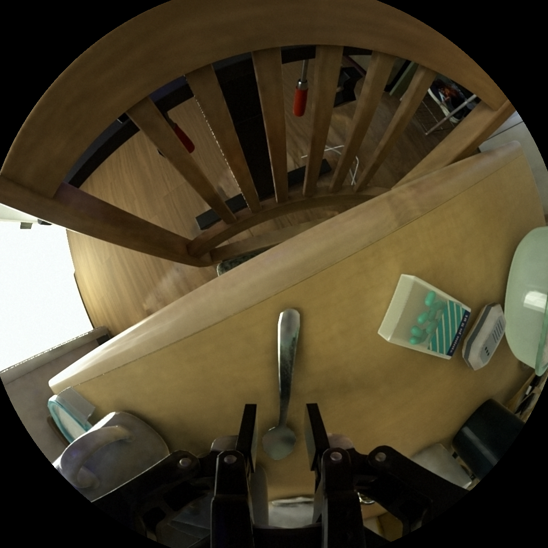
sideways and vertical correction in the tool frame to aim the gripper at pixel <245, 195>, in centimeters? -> 4.3 cm to the left; 18.3 cm up
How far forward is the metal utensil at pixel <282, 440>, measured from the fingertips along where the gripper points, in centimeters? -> 2.2 cm
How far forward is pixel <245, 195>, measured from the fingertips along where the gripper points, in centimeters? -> 16.7 cm
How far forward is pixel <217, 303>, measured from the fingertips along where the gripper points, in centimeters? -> 2.2 cm
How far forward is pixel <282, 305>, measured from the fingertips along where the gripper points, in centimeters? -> 2.1 cm
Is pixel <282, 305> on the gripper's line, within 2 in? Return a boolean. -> false
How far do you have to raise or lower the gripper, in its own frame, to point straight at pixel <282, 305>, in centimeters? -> 6.5 cm up
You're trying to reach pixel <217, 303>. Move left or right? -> left
